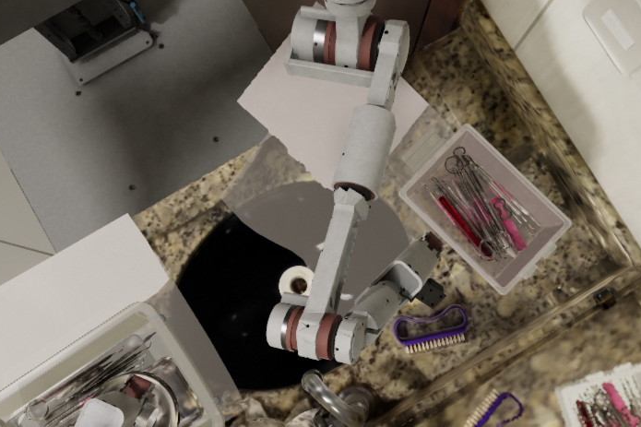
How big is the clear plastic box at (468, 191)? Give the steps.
Physical size ≈ 22.0 cm
Edge pixels: (416, 141), (538, 260)
Apparent size = sqrt((538 - 416)^2 + (260 - 141)^2) = 170 px
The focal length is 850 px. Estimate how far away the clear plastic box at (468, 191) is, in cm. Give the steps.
Distance from the camera = focal length * physical size / apparent size = 850 * 22.0 / 170 = 110.0 cm
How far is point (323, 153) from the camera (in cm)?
119.7
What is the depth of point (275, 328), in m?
0.862
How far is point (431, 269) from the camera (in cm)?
99.7
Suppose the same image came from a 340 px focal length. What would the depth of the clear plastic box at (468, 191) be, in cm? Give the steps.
Distance from the camera = focal length * physical size / apparent size = 340 * 22.0 / 170 = 44.0 cm
